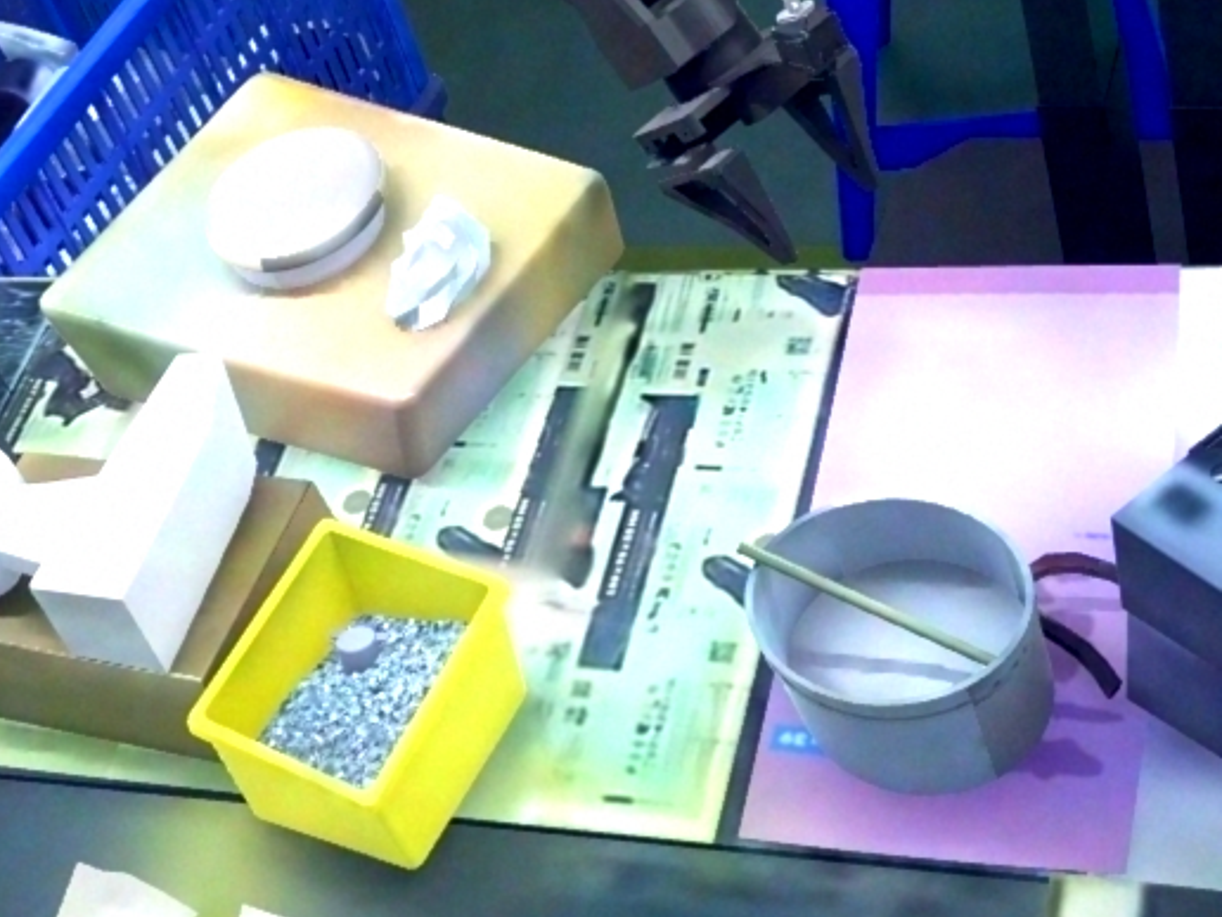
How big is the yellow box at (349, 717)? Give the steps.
Actual size ≈ 16.4 cm
Opposite edges: (282, 826), (448, 559)
Size in the image = √((448 - 282)² + (826 - 559)²) = 314 px
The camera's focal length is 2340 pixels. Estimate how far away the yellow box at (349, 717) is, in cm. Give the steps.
Depth = focal length · actual size / size in the image = 2340 · 16.4 / 314 = 122.2 cm
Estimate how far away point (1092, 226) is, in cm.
180.8
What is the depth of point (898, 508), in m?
1.158
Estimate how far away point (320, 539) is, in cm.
126.8
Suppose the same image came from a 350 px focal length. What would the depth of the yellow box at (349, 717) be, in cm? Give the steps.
Depth = focal length · actual size / size in the image = 350 · 16.4 / 314 = 18.3 cm
